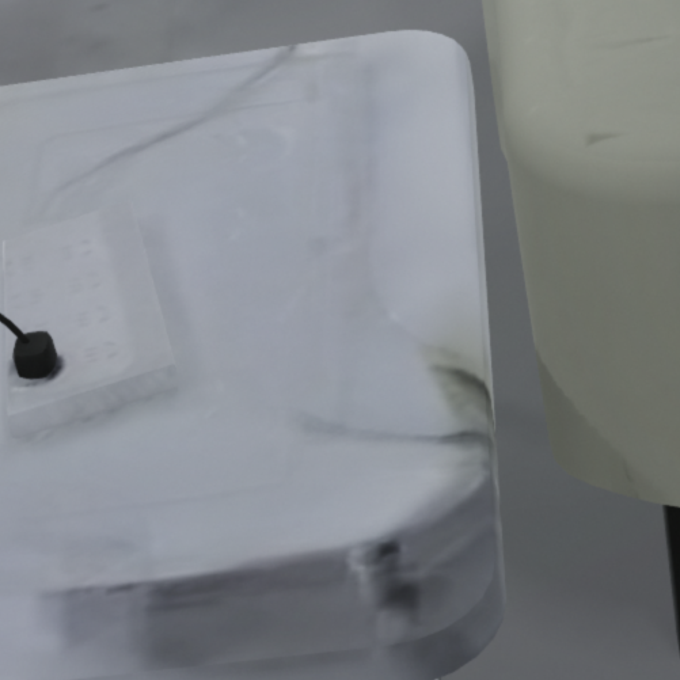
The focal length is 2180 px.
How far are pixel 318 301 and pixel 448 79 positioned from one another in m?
0.283

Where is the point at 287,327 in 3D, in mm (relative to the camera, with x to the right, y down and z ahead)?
(-34, -8, 1388)

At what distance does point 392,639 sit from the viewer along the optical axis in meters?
1.144

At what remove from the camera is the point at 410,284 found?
1.404 meters

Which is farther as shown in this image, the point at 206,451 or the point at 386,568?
the point at 206,451

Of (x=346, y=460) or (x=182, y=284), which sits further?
(x=182, y=284)

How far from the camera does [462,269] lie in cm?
140.8

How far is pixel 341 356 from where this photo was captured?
1353mm

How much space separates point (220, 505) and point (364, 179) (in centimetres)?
34.5

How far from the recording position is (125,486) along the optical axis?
50.56 inches

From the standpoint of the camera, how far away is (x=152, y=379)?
1.341 m

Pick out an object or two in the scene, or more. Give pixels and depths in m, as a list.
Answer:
- power strip (98,262): 1.446 m
- black plug (41,356): 1.335 m

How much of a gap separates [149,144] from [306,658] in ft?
1.865

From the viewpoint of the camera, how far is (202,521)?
1.246 m

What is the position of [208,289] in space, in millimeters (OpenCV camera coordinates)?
(-87, -33, 1438)

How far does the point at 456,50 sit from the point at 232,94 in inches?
6.80

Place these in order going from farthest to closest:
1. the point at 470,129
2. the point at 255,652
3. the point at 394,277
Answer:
the point at 470,129
the point at 394,277
the point at 255,652

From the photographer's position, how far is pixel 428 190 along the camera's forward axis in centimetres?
149.2
